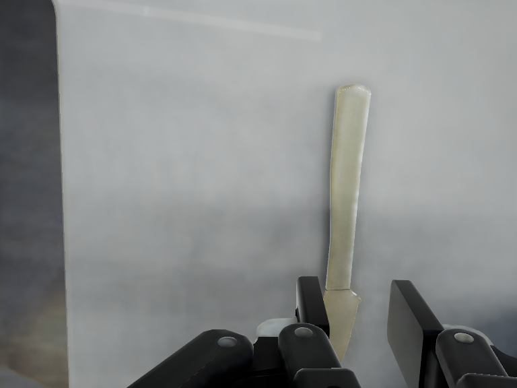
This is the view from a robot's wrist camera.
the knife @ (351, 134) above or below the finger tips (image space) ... Above
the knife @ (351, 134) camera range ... 17.5 centimetres
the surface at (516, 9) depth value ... 16.0 centimetres
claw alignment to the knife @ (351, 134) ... Right by 0.1 centimetres / up by 5.5 centimetres
